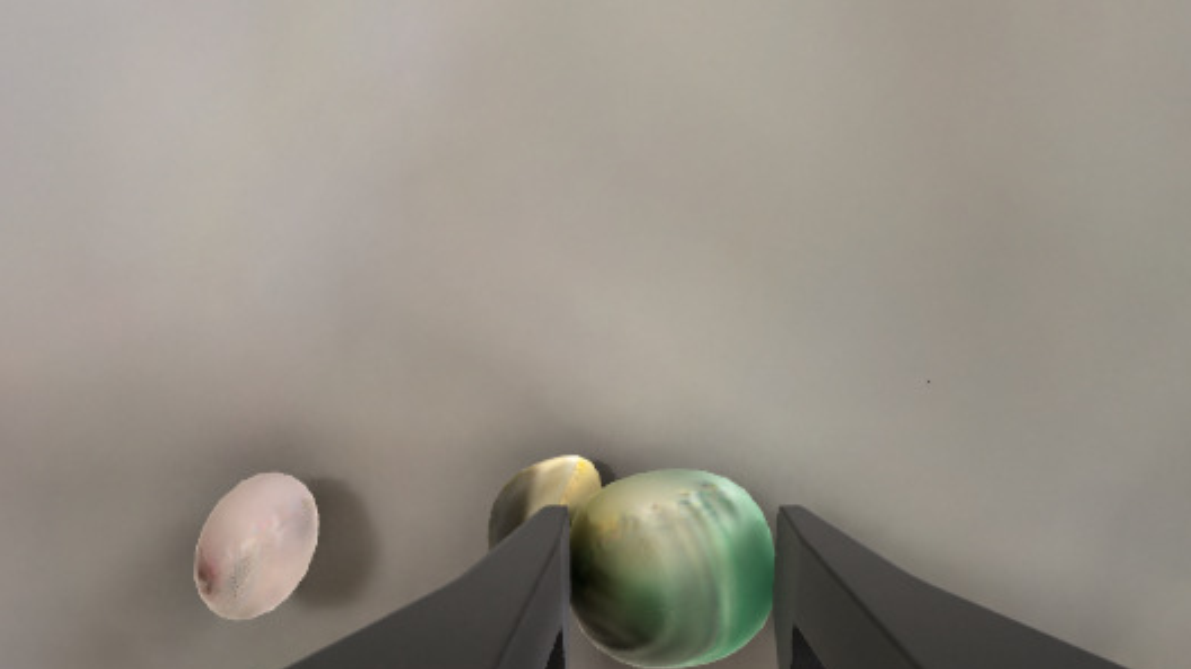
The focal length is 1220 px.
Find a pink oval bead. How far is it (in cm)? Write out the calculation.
Position in the image: (237, 573)
Opposite edges: (213, 610), (299, 481)
Apparent size = √((299 − 213)² + (610 − 481)²) = 155 px
Actual size ≈ 1.7 cm
Depth = focal length × actual size ÷ apparent size = 1220 × 1.7 ÷ 155 = 13.4 cm
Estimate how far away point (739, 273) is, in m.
0.14
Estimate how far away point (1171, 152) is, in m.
0.13
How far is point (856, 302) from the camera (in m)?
0.14
